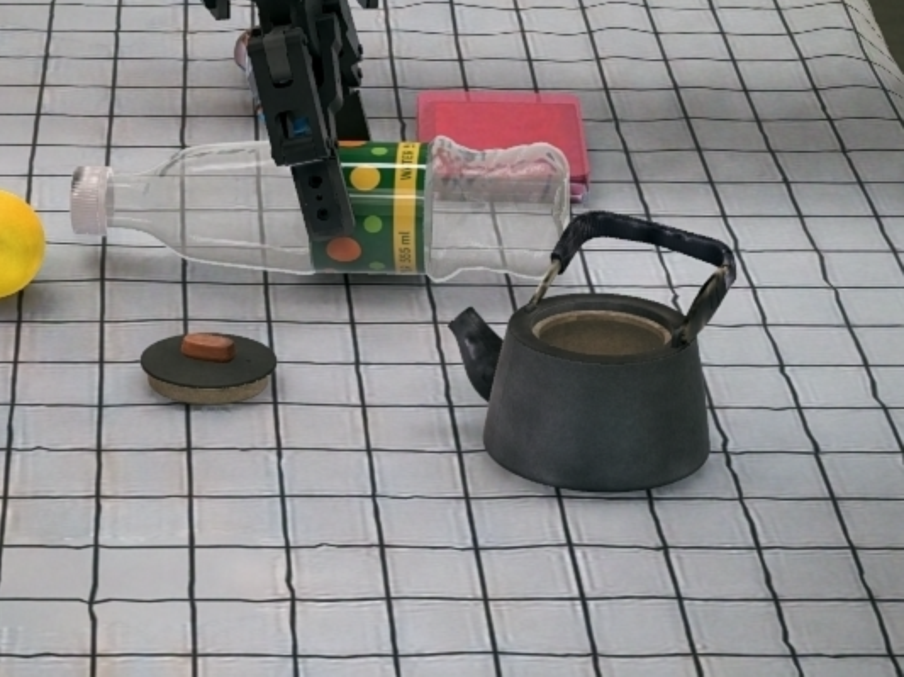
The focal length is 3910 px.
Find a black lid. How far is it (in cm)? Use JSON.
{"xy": [233, 374], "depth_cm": 169.8}
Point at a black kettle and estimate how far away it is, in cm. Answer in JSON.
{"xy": [558, 421], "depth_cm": 161.7}
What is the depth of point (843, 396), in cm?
172.6
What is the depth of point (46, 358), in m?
1.744
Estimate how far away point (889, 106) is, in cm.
208.8
